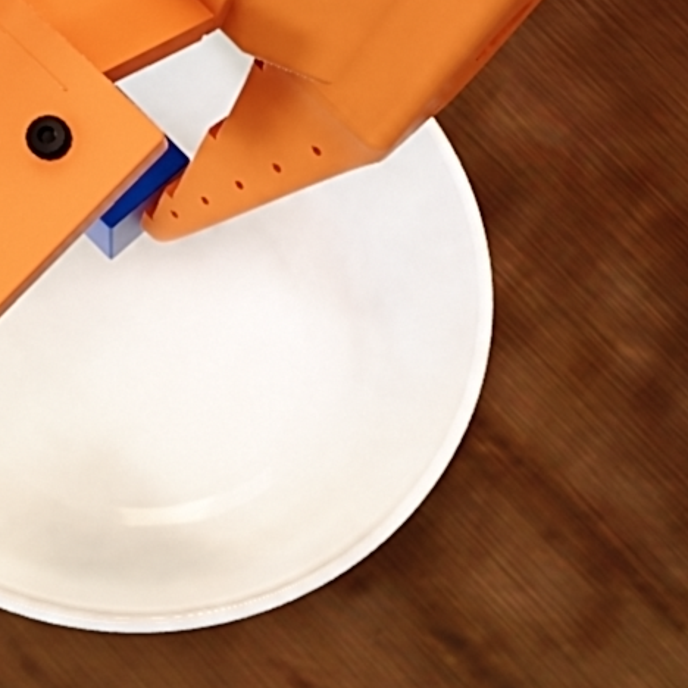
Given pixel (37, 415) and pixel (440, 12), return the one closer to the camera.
Pixel (440, 12) is in front.

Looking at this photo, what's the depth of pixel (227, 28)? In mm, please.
The depth is 106 millimetres.

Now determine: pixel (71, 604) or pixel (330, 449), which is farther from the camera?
Pixel (330, 449), I'd say.

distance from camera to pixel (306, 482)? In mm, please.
213 millimetres, roughly.

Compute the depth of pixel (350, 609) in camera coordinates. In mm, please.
It's roughly 221 millimetres from the lens.

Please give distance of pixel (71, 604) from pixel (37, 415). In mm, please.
Best guess: 63 millimetres.

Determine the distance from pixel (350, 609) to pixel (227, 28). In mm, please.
Roughly 152 millimetres in a straight line.

